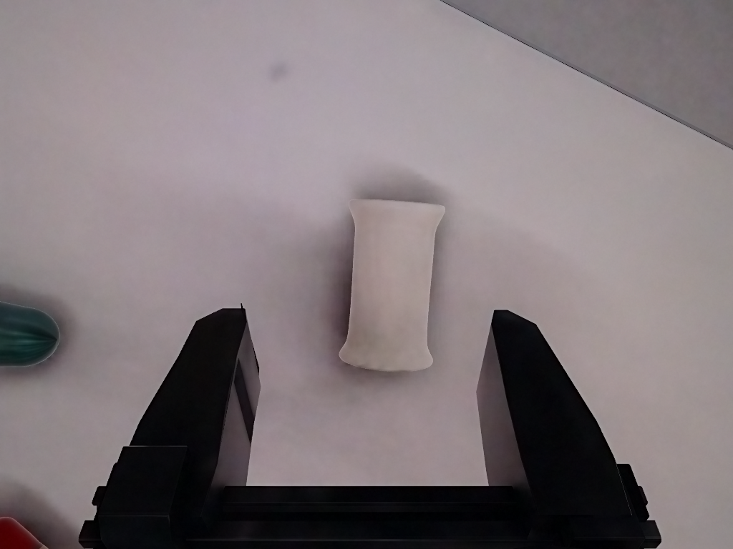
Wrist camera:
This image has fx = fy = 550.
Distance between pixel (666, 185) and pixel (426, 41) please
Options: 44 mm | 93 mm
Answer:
93 mm
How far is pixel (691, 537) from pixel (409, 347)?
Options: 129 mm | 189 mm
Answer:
129 mm
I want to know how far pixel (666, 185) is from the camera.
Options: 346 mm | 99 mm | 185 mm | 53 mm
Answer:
185 mm
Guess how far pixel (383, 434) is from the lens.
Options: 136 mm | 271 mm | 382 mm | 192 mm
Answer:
192 mm
